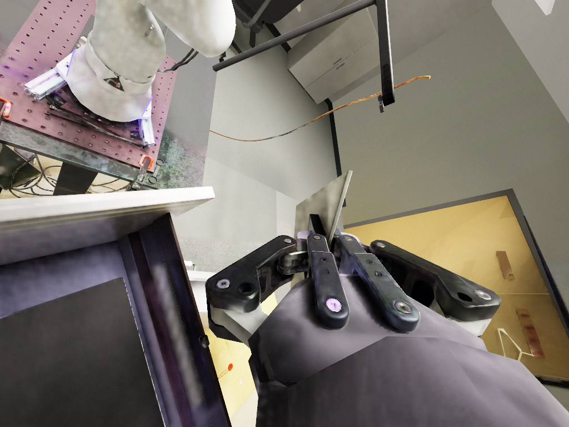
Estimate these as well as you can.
Seen from the camera, which is farther off, the surface at x=313, y=343 or the surface at x=145, y=213?
the surface at x=145, y=213

If I'm looking through this camera, how far away is the surface at x=253, y=199? A rough figure will do. Don't use digits.
two hundred eight centimetres

between the surface at x=99, y=252 and the surface at x=108, y=377 which is further from camera
the surface at x=99, y=252

Is the camera more than 14 centimetres away from the surface at x=308, y=368? Return a boolean.
false

i need the depth for the surface at x=14, y=203
A rough figure will do. Don't use digits.
fourteen centimetres

